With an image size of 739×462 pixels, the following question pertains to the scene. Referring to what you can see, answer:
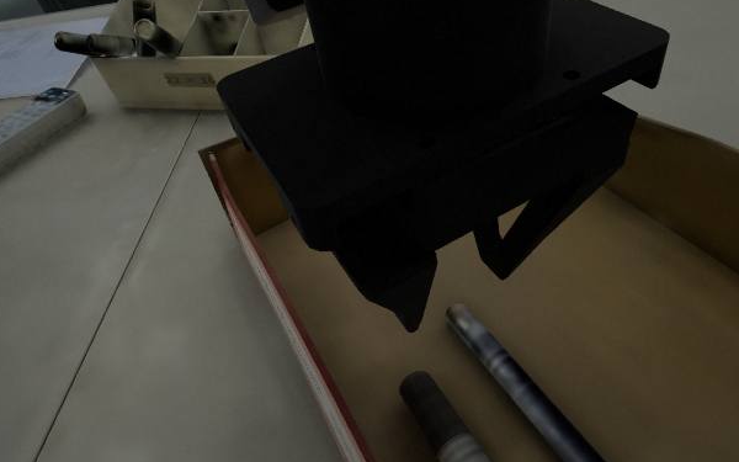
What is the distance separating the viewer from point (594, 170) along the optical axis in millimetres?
136

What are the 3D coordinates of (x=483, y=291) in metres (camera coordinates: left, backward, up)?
(-0.065, -0.294, -0.034)

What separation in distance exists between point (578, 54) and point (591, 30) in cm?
1.3

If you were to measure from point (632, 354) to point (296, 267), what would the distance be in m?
0.196

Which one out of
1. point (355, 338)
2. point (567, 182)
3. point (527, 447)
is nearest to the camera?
point (567, 182)

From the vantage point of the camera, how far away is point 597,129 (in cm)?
13.1

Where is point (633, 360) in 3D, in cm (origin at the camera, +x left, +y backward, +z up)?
(-12.8, -25.0, -6.3)

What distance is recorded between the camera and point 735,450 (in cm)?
21.5

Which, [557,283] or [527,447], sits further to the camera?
[557,283]

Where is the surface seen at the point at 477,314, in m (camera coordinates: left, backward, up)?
(-0.059, -0.283, -0.046)

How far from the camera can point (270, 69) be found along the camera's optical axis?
141 millimetres

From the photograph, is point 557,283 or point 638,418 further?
point 557,283

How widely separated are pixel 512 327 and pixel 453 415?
67 mm

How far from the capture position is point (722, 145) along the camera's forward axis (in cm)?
24.8

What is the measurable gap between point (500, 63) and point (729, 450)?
0.208 m

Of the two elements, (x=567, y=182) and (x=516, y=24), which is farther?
(x=567, y=182)

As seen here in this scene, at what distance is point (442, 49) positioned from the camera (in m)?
0.099

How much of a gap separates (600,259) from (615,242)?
17 mm

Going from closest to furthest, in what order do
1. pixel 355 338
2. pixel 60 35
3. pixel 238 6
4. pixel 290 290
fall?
1. pixel 355 338
2. pixel 290 290
3. pixel 60 35
4. pixel 238 6

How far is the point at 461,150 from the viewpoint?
0.356 ft

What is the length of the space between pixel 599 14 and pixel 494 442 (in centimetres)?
18.3

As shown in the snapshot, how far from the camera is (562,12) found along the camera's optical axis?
138 mm

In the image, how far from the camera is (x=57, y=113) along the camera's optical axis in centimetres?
51.0
